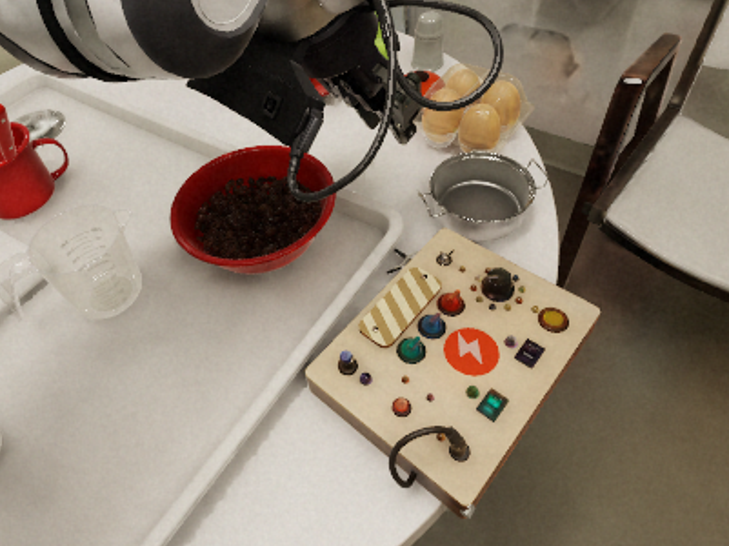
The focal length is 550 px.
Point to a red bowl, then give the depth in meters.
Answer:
(259, 166), 0.575 meters

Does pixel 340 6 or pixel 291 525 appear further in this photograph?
pixel 291 525

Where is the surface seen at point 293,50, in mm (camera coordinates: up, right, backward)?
(155, -50, -362)

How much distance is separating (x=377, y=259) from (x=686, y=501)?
3.053 ft

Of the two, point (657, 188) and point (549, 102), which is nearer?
point (657, 188)

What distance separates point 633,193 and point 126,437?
0.895 meters

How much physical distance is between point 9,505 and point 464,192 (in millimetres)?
492

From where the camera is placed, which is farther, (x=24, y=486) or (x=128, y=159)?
(x=128, y=159)

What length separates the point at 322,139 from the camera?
0.663m

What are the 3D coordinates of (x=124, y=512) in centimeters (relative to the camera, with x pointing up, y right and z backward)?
(-17.3, -17.8, -40.8)

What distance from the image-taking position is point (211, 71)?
278 millimetres

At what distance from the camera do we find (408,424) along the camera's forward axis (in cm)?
41.5

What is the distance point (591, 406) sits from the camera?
4.022ft

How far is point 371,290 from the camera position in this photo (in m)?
0.523

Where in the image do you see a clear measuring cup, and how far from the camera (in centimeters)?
[95,237], 51.3 centimeters

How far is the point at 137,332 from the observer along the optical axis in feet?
1.642

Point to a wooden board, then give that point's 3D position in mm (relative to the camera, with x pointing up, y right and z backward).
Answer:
(504,361), at (-64, 104, -442)

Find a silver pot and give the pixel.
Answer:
(464,181)

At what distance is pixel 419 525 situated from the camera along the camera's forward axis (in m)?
0.404

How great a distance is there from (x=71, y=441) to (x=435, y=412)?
0.291m

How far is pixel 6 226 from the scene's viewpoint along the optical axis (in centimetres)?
59.4

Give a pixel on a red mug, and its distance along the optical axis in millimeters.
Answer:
[26,173], 570 millimeters
